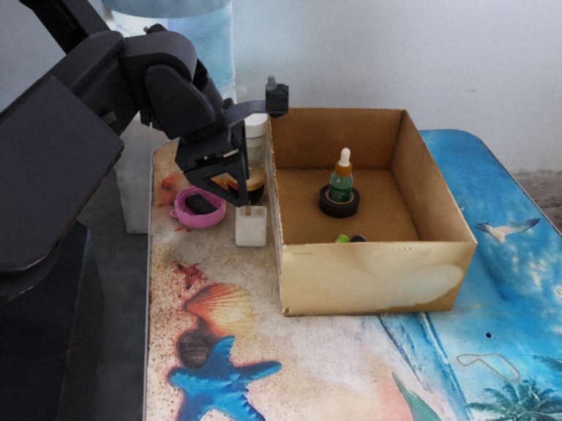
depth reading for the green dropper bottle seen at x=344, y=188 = 74 cm.
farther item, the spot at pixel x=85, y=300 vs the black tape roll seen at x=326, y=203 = The spot at pixel x=85, y=300.
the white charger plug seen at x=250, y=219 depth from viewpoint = 68 cm.
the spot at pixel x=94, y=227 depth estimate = 139 cm.
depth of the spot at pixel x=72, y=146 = 41 cm.
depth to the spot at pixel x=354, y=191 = 77 cm.
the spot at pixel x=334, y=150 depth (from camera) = 82 cm.
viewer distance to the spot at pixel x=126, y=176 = 126 cm.
